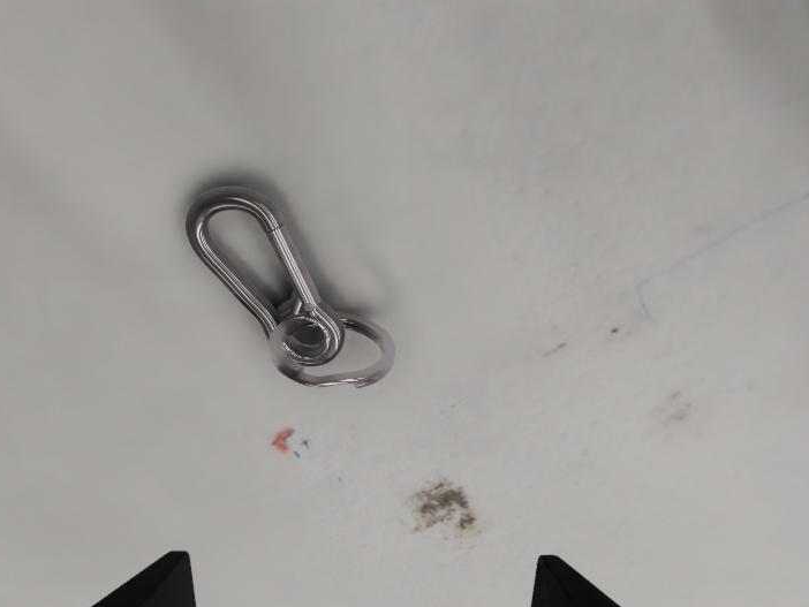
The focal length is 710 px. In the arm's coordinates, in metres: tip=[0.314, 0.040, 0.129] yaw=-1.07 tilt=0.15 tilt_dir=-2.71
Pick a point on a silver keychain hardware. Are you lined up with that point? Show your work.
Silver keychain hardware: pixel (281, 329)
Where the gripper would land: (376, 326)
Error right in the image: about -0.022 m
Error up in the image: about 0.005 m
Image right, in the arm's axes = (cos(yaw), sin(yaw)) = (cos(-1.07), sin(-1.07)) = (0.480, -0.877)
Image up, in the arm's axes = (-sin(yaw), cos(yaw)) = (0.877, 0.480)
Move = error right * image right + error up * image up = -0.022 * (0.480, -0.877) + 0.005 * (0.877, 0.480) = (-0.006, 0.022) m
Goal = tip + move = (0.314, 0.040) + (-0.006, 0.022) = (0.308, 0.062) m
Distance to move = sqrt((-0.006)^2 + 0.022^2) = 0.023 m
Lined up (within 0.02 m)? 0.023 >= 0.02, so no
